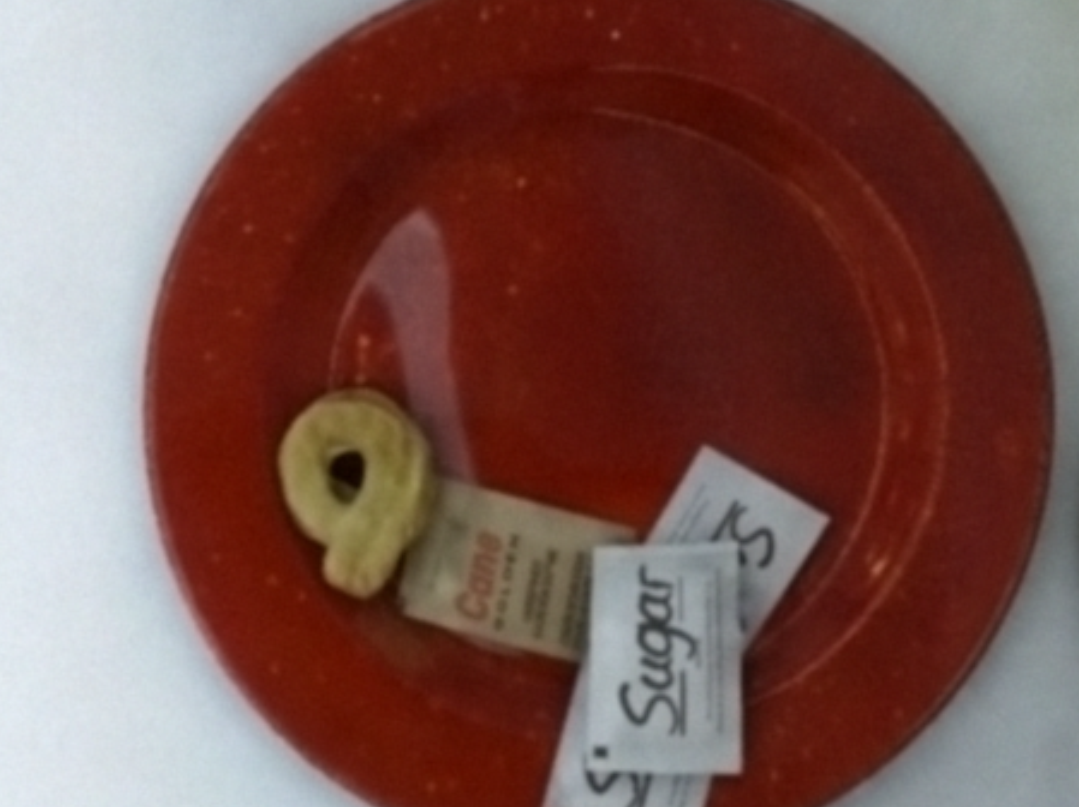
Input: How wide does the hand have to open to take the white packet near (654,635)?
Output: Approx. 39 millimetres.
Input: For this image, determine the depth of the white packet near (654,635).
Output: Approx. 220 millimetres.
